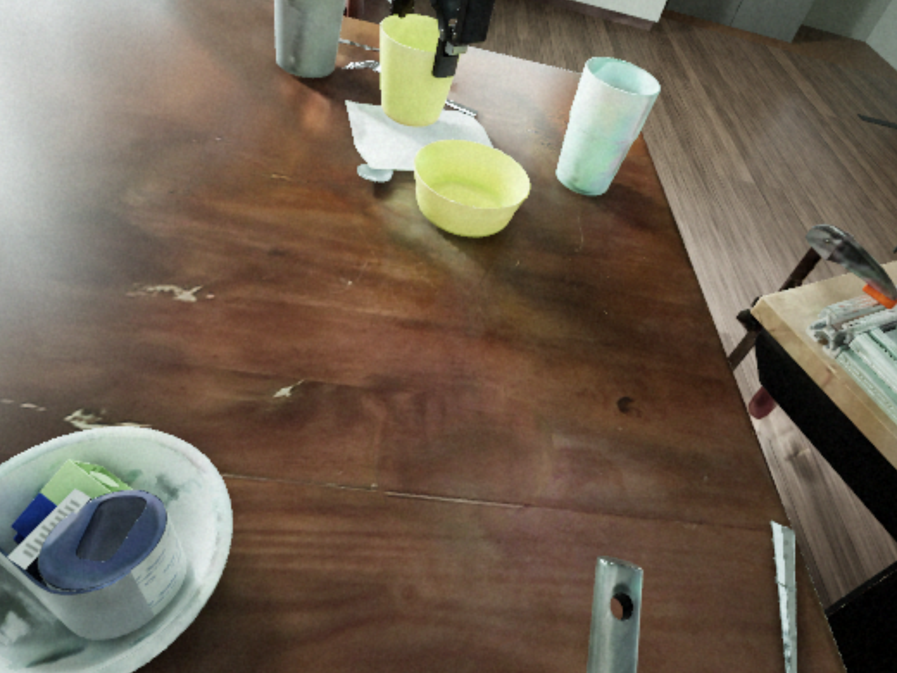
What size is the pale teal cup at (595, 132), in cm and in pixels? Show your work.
True span ≈ 15.8 cm
Opposite edges: (569, 189), (629, 63)
Span in the image = sqrt((629 - 569)^2 + (189 - 63)^2) = 140 px
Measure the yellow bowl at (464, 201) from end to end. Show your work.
True span ≈ 11.8 cm
Opposite edges: (416, 188), (529, 188)
Span in the image = 529 - 416 = 113 px
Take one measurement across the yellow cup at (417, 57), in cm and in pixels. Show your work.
True span ≈ 10.6 cm
Opposite edges: (417, 15), (417, 127)
Span in the image = 127 - 15 = 112 px
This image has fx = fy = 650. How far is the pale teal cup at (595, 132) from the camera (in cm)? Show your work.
Distance from the camera = focal length * true span / span in the image = 650 * 15.8 / 140 = 73.4 cm
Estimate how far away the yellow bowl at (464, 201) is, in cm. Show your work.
Distance from the camera = focal length * true span / span in the image = 650 * 11.8 / 113 = 67.9 cm
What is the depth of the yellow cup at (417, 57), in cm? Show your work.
Distance from the camera = focal length * true span / span in the image = 650 * 10.6 / 112 = 61.5 cm
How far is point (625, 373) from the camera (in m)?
0.565
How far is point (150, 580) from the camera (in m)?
0.317
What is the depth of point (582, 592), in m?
0.410
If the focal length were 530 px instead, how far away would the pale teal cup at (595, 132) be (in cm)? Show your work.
Distance from the camera = focal length * true span / span in the image = 530 * 15.8 / 140 = 59.8 cm
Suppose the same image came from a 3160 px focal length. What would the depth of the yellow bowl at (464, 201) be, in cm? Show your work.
Distance from the camera = focal length * true span / span in the image = 3160 * 11.8 / 113 = 330.0 cm
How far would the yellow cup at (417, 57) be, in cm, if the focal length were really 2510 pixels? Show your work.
Distance from the camera = focal length * true span / span in the image = 2510 * 10.6 / 112 = 237.6 cm
